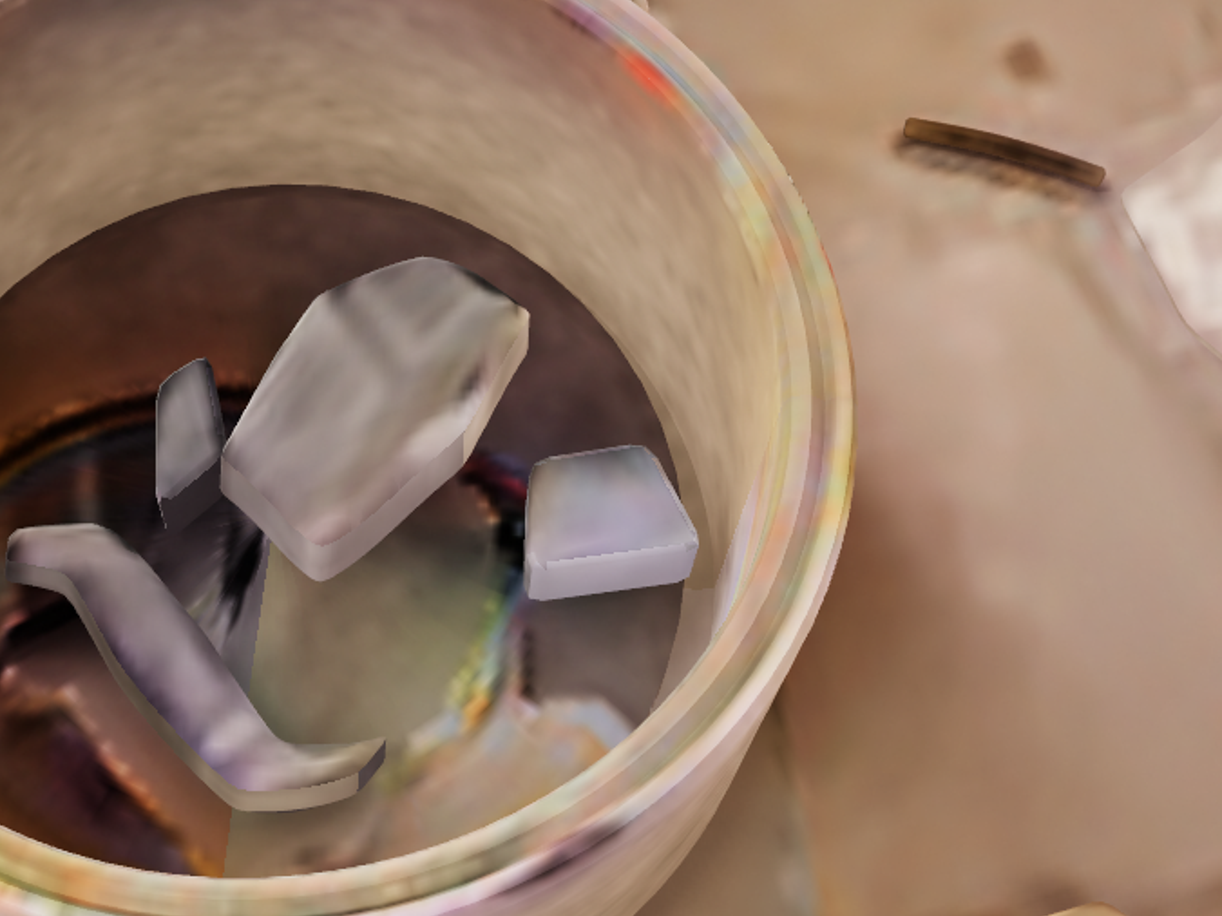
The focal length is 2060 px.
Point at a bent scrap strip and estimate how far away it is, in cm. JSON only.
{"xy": [156, 632], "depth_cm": 31.0}
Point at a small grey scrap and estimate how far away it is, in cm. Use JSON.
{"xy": [187, 420], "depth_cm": 31.8}
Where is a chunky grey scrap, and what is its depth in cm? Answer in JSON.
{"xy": [359, 350], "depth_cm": 30.9}
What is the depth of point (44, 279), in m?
0.355
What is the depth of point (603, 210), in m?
0.332
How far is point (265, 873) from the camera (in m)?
0.305
